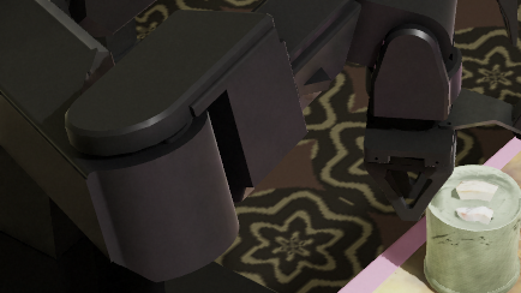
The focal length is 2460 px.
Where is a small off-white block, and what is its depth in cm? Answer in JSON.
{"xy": [477, 191], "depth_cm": 198.1}
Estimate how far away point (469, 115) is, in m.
1.825
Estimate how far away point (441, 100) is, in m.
1.781
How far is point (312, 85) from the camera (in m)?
1.699
